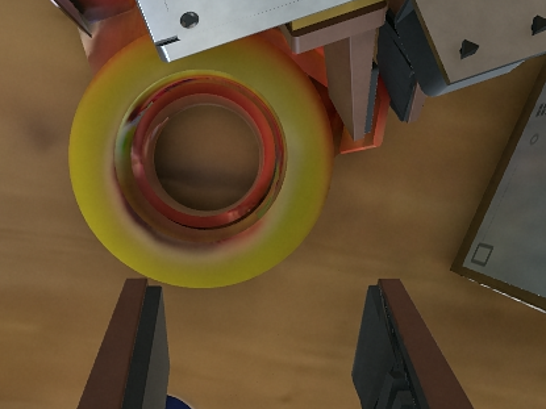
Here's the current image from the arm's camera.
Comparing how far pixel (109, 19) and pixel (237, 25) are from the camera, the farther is pixel (109, 19).
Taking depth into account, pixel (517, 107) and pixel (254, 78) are 149 mm apart.
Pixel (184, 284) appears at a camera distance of 198 mm.
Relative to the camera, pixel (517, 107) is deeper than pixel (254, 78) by 62 mm.
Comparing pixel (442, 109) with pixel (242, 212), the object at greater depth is pixel (442, 109).
